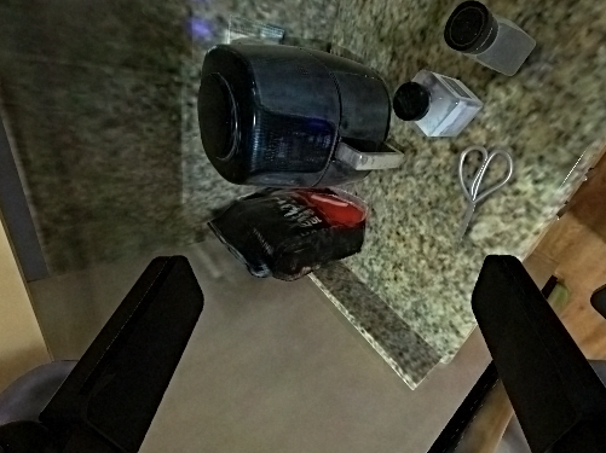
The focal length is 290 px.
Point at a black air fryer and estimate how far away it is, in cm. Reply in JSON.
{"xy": [309, 115], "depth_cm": 47.7}
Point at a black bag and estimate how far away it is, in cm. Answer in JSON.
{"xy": [273, 224], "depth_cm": 66.2}
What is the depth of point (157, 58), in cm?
52.1
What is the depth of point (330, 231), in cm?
70.2
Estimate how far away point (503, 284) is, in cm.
6.9
